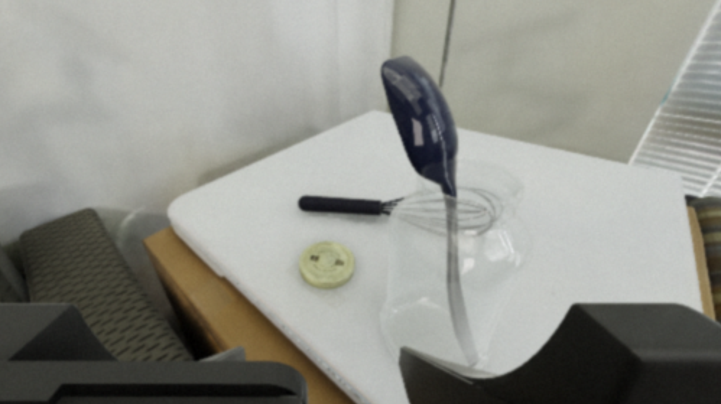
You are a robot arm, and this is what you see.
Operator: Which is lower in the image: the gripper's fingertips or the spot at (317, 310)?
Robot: the gripper's fingertips
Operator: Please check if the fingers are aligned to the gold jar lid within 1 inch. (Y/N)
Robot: N
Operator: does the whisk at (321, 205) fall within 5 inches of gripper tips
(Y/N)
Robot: N
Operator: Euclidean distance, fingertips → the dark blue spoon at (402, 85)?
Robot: 5.9 inches
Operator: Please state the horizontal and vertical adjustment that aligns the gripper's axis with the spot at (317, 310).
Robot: 0.2 inches to the left; 3.9 inches down
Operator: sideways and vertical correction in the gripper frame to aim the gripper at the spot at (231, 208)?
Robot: 5.4 inches to the left; 2.9 inches down
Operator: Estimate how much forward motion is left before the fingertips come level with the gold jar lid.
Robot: 6.9 inches
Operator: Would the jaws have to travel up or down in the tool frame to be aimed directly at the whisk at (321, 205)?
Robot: down
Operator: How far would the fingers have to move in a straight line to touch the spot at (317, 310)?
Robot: 6.5 inches
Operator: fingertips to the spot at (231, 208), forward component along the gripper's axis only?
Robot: 12.3 inches
